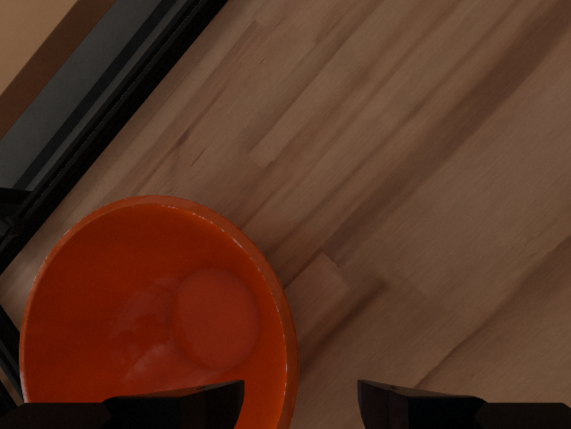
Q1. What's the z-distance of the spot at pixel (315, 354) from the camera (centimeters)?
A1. 28.7

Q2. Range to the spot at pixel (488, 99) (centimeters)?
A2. 25.4

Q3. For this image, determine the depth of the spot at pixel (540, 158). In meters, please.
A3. 0.240

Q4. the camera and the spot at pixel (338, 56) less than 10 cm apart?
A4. no

